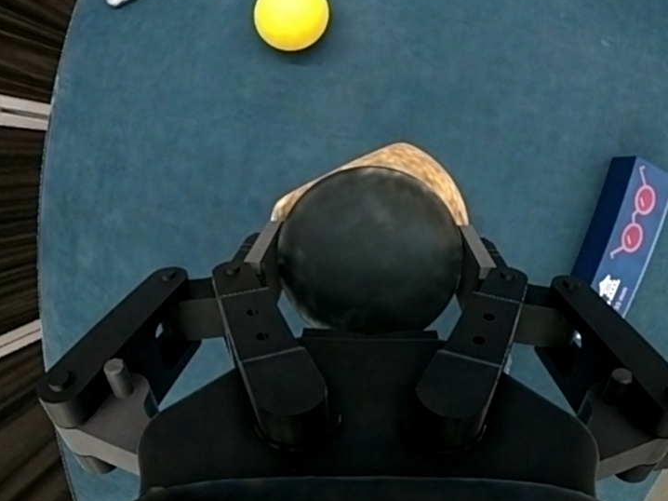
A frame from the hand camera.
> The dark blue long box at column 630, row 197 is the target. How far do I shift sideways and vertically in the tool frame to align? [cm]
right by 18.9 centimeters, down by 1.3 centimeters
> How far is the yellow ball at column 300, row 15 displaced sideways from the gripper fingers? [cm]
left by 4.3 centimeters
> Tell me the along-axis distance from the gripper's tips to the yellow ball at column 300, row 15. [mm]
118 millimeters
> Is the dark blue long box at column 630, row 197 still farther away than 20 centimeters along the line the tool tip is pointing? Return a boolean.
false
